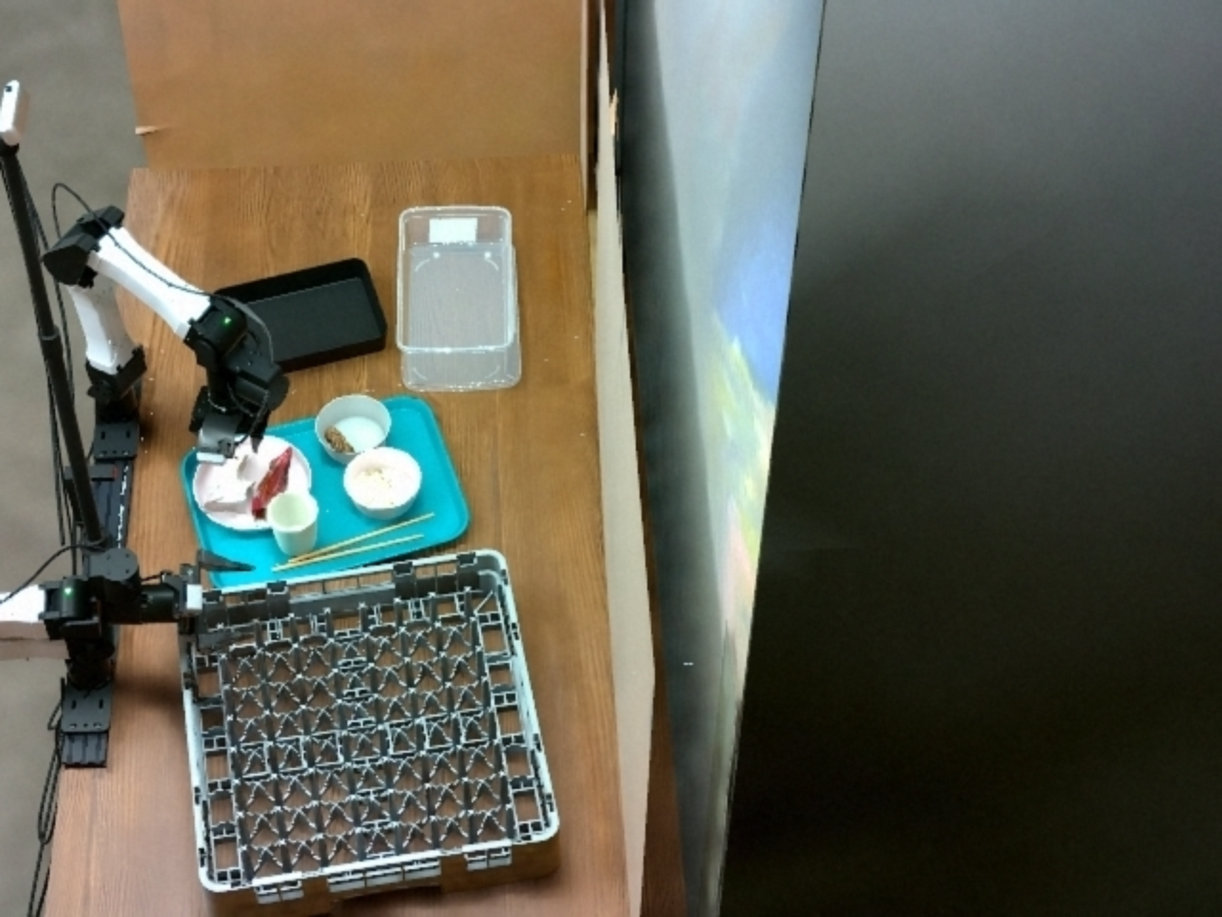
Depth comparison of the clear plastic bin at (445, 283) and the grey dishwasher rack at (489, 870): the farther is the clear plastic bin.
The clear plastic bin at (445, 283) has a width of 19 cm.
The camera is separated from the white crumpled napkin by 349 cm.
